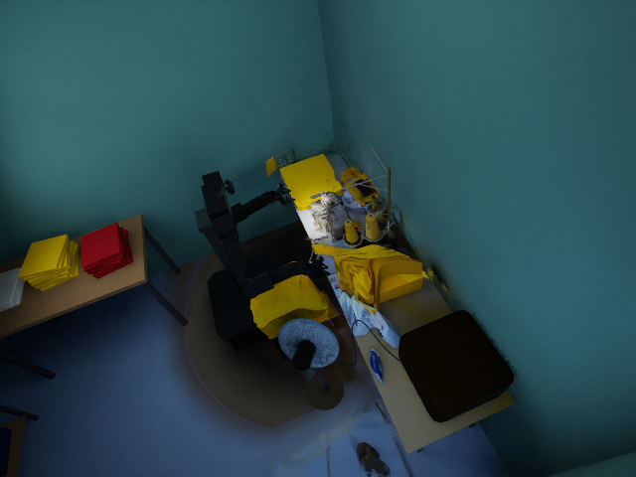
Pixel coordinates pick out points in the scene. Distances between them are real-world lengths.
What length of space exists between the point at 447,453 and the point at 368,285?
1185mm

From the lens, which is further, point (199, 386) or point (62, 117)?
point (199, 386)

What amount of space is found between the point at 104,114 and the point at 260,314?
61.40 inches

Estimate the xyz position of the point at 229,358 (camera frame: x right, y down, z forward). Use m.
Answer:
(-0.679, 0.915, 2.731)

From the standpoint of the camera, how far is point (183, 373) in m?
2.71

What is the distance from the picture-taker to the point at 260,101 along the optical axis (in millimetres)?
2496

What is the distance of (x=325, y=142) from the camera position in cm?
294.1

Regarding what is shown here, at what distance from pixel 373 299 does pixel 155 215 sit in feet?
6.39

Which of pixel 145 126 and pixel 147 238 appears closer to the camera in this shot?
pixel 145 126

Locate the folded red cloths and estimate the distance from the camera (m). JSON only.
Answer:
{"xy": [97, 248], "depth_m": 2.406}

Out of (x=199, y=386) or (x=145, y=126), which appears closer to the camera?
(x=145, y=126)

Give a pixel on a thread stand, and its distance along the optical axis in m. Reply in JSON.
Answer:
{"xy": [389, 219], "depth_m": 2.072}

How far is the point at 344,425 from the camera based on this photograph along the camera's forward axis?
232.8 cm

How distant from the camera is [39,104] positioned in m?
2.04

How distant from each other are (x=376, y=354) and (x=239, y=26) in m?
2.02

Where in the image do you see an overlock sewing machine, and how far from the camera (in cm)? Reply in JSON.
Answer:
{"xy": [334, 199], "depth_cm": 232.2}

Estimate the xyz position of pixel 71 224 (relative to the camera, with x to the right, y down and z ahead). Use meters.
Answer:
(-1.835, -0.107, 2.656)

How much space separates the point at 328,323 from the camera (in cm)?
278.4

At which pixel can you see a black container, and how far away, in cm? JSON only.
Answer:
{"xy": [459, 377], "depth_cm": 153.8}

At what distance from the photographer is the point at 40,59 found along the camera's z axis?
1.90 meters

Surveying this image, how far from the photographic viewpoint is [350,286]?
1.98 m
